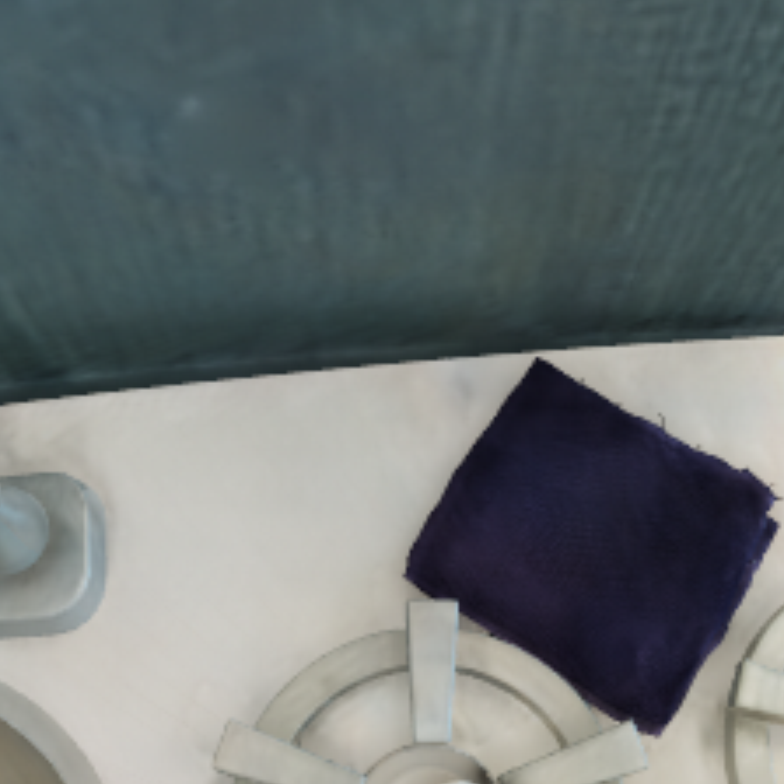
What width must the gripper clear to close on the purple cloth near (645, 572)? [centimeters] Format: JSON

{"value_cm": 11.3}

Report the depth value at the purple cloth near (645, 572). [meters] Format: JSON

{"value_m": 0.337}

